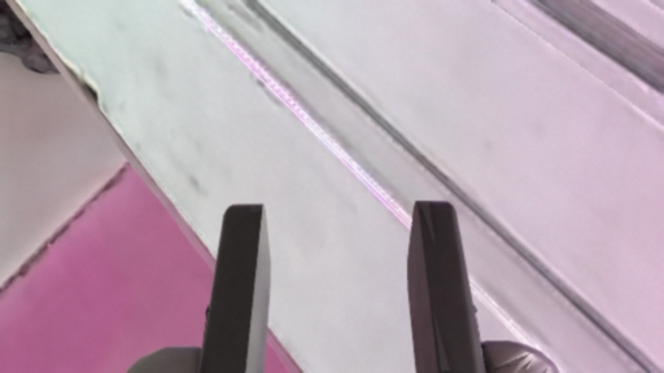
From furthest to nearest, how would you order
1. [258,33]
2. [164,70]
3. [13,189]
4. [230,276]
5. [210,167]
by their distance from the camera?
[13,189] > [258,33] > [164,70] > [210,167] > [230,276]

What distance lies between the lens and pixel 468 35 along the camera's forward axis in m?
0.407

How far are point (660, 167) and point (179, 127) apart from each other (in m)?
0.254

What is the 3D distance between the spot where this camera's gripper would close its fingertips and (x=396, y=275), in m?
0.196

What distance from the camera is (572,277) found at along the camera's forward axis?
0.318 meters

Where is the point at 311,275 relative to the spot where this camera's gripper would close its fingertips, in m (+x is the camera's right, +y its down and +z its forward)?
(-0.011, 0.032, 0.192)

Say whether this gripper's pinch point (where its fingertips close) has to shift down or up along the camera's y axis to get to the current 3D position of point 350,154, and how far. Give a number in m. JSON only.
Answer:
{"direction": "up", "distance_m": 0.026}

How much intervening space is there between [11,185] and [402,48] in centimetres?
55.5

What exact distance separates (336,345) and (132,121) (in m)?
0.169

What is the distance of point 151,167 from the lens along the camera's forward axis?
0.352m

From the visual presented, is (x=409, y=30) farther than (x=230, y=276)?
Yes

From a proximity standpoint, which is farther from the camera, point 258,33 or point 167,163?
point 258,33

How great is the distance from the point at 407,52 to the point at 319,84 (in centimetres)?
5.6

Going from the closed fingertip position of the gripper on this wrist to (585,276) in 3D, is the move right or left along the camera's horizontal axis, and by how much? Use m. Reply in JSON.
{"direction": "right", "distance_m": 0.118}

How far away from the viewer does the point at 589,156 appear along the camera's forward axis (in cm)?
35.6

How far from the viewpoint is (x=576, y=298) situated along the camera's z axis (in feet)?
1.027

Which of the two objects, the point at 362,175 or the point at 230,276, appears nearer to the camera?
the point at 230,276

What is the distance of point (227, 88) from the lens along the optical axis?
38.1cm

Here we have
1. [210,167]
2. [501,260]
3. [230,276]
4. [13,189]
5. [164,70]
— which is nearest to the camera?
[230,276]

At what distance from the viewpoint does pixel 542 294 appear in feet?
1.046

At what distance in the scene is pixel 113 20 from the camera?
41.5cm

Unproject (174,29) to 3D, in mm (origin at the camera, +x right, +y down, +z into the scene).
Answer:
(-95, -95, 409)

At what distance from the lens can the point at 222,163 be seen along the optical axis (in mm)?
352

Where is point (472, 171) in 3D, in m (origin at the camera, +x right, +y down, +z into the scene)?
(0.073, -0.008, 0.353)

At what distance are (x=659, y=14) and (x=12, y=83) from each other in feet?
1.926

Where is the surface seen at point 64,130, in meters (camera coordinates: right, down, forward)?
(-0.303, -0.064, 0.766)

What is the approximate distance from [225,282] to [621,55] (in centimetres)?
36.4
